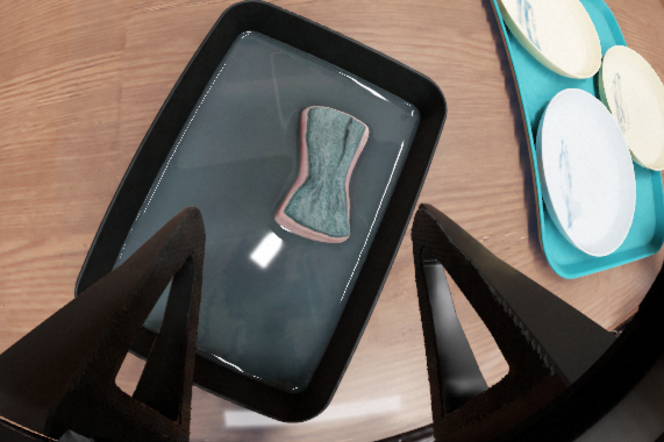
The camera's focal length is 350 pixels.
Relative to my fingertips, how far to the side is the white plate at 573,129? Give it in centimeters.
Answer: Right 29.8 cm
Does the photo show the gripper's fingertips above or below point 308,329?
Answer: Above
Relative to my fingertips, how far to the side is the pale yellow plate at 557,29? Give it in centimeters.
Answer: Right 31.9 cm
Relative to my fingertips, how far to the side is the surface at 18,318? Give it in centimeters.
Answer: Left 25.3 cm
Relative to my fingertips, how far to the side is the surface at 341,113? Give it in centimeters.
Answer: Right 2.4 cm
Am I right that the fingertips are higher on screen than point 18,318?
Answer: Yes
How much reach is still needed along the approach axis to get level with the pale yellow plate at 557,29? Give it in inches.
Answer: 12.1 in
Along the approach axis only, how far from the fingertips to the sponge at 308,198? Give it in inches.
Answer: 3.9 in
